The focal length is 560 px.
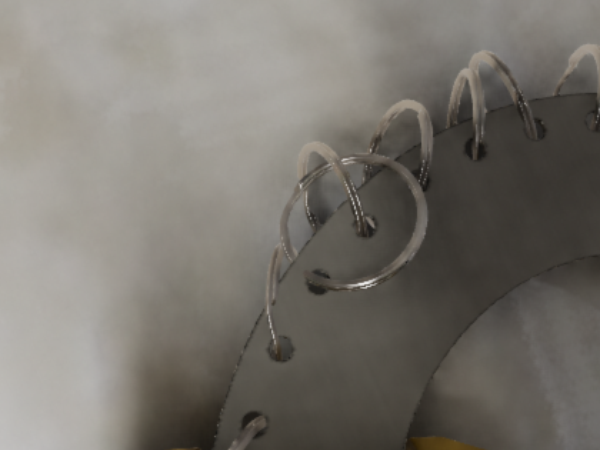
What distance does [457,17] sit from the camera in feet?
0.404

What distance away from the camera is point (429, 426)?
108mm

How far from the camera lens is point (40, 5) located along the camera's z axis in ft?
0.366

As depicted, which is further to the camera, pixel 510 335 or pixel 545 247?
pixel 510 335

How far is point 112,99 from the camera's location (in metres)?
0.110

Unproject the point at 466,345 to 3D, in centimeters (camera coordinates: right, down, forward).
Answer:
(3.3, 2.4, 11.2)

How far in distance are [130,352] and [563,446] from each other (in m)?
0.087

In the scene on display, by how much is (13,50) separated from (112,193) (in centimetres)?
3.4

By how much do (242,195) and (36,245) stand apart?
3.9 cm

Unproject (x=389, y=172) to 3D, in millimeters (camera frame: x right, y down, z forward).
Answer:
(14, -8, 88)

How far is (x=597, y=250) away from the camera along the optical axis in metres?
0.092

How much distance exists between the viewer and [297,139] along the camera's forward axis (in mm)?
114

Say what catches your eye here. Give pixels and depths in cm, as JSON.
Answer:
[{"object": "grey ring", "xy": [430, 243], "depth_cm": 8.8}]

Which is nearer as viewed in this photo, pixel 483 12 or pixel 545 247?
pixel 545 247

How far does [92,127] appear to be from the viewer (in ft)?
0.358

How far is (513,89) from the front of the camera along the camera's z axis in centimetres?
9.3

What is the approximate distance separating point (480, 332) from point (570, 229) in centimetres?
3.0

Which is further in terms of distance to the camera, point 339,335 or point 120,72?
point 120,72
